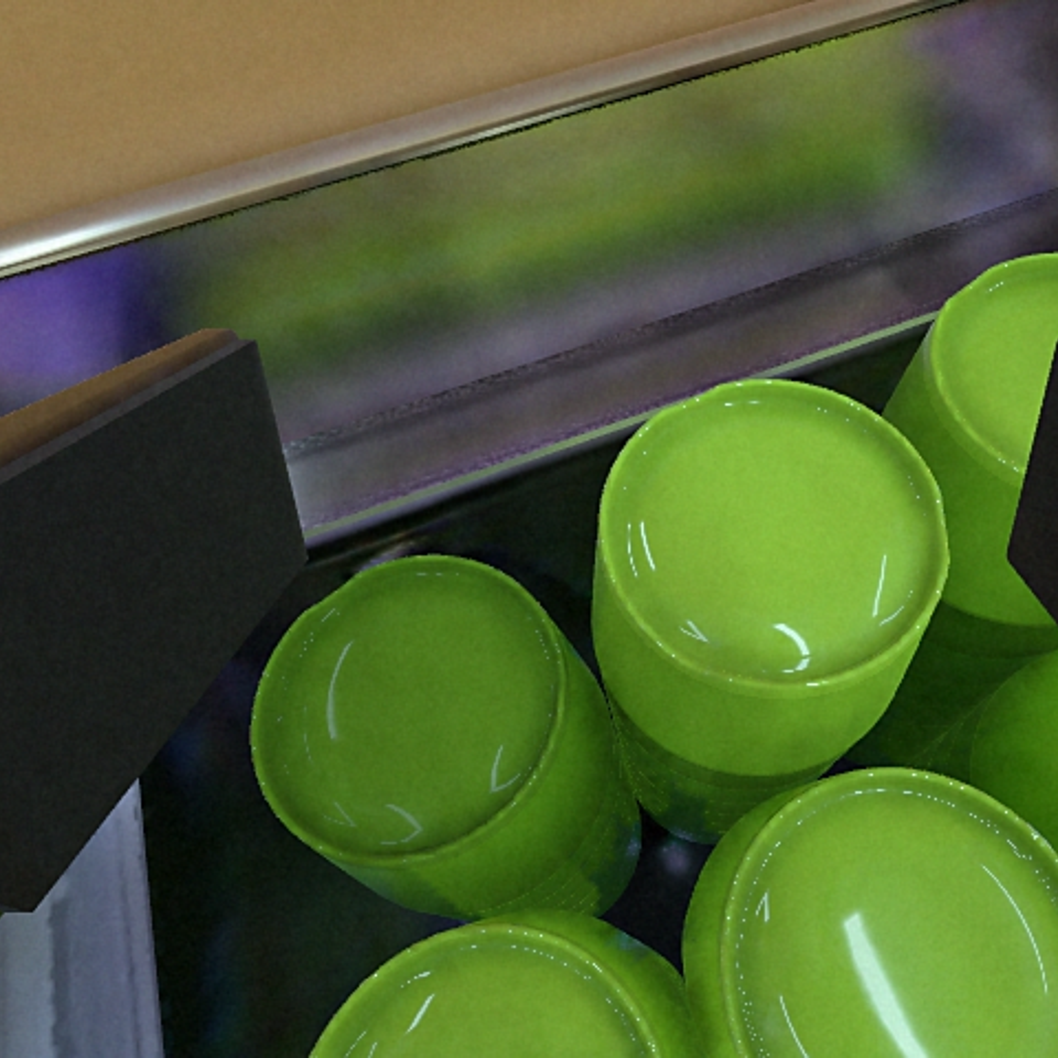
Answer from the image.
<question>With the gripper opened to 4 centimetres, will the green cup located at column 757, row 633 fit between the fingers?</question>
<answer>No.</answer>
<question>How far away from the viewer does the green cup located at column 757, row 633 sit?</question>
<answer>19.9 centimetres.</answer>
